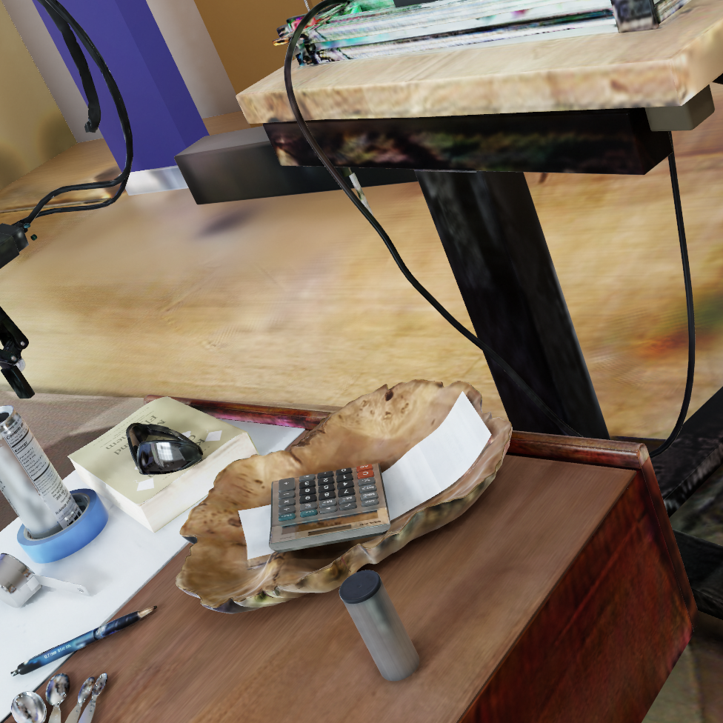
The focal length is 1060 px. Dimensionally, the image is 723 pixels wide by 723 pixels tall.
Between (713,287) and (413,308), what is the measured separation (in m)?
0.664

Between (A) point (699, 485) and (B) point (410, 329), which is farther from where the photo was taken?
(B) point (410, 329)

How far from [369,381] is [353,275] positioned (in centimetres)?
57.1

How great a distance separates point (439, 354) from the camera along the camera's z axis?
6.862 feet

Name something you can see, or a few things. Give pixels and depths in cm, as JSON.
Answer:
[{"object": "white paper slip", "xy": [433, 463], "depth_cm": 94.3}, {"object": "grey calculator", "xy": [297, 527], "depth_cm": 88.5}, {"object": "speckled cylinder", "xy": [55, 502], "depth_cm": 109.6}]

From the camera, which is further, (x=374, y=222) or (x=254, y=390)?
(x=254, y=390)

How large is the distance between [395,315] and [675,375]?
763 mm

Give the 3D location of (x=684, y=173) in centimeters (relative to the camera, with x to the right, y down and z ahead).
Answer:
(72.2, -41.9, 238.1)

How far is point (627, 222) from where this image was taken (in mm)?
2278

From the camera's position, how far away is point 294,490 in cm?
95.0

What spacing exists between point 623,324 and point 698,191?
0.526 m

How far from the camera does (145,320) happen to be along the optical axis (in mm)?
2935

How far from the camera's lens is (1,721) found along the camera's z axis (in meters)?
0.897

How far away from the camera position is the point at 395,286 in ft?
8.094

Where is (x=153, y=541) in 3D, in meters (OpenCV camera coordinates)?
(-0.208, 0.180, 1.057)

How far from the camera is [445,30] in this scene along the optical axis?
3.353ft

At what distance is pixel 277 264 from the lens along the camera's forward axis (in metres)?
2.913

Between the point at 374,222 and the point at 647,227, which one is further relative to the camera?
the point at 647,227
